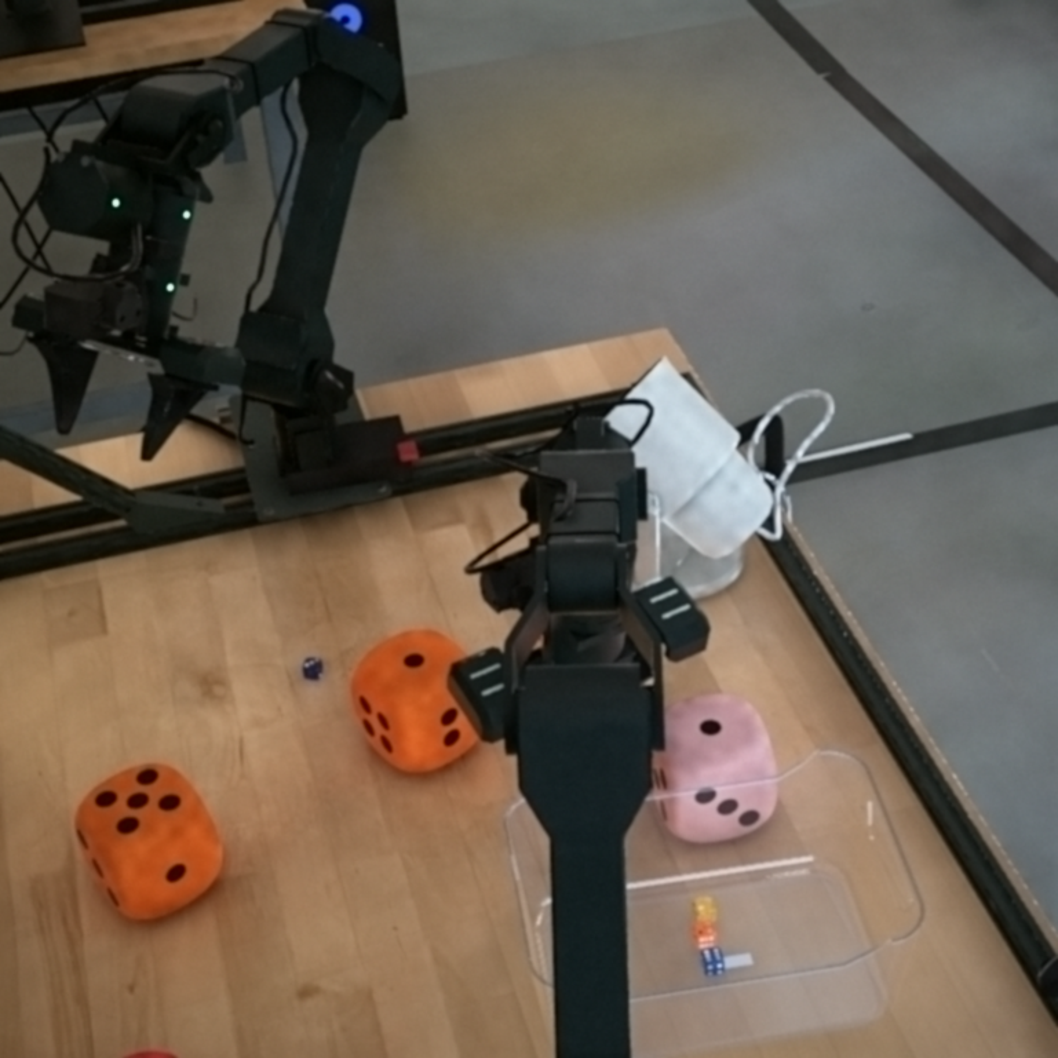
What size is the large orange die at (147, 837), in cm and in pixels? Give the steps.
Actual size ~ 10.6 cm
Edge pixels: (116, 774), (182, 906)
Apparent size = sqrt((182 - 116)**2 + (906 - 774)**2) = 148 px
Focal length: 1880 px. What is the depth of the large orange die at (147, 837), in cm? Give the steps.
Distance = focal length * actual size / apparent size = 1880 * 10.6 / 148 = 134.6 cm
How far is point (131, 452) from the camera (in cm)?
181.5
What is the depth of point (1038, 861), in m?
2.316
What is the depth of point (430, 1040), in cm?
125.4
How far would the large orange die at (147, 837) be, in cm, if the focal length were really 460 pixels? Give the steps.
Distance = focal length * actual size / apparent size = 460 * 10.6 / 148 = 32.9 cm
